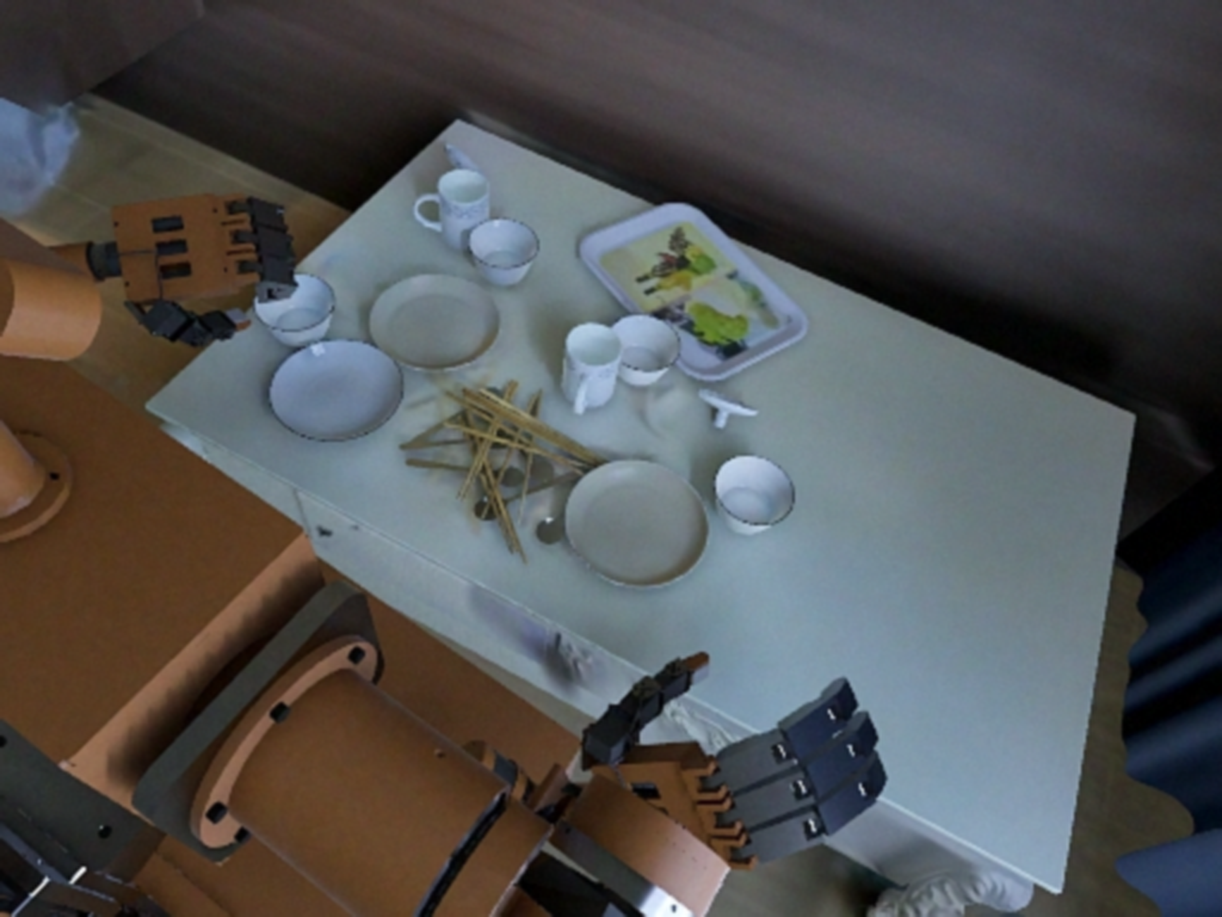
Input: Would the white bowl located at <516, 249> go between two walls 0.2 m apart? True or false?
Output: true
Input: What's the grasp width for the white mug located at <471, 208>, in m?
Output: around 0.08 m
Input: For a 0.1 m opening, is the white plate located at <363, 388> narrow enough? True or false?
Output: false
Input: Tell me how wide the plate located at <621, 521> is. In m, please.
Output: around 0.19 m
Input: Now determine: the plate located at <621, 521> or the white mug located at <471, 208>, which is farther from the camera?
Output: the white mug
